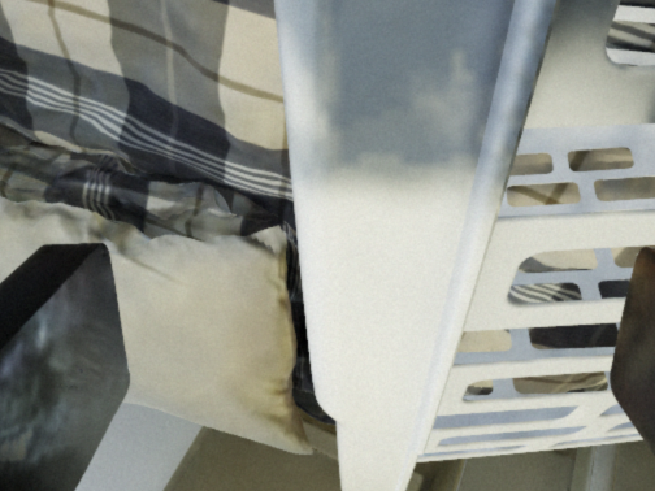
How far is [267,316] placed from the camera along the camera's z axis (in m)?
0.707

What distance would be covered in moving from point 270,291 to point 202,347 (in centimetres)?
12.8

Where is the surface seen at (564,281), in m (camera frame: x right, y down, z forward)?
(0.167, 0.025, 0.395)

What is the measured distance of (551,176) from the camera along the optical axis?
0.455 meters

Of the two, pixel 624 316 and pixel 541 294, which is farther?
pixel 541 294

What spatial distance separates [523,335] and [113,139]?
1.983ft

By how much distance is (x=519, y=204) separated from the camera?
563 millimetres

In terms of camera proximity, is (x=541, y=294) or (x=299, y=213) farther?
(x=541, y=294)

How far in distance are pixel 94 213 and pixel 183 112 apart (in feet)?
0.608

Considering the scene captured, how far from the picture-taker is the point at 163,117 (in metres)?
0.716

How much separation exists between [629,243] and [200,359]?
2.278ft

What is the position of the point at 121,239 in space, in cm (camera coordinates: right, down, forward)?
(-26.4, -0.7, 73.5)

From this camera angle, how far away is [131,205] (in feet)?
2.588

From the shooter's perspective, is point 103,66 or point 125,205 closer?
point 103,66

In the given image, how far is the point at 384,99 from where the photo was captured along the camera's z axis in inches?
2.46

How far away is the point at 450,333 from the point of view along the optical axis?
0.086 meters

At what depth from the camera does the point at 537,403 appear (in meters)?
0.194
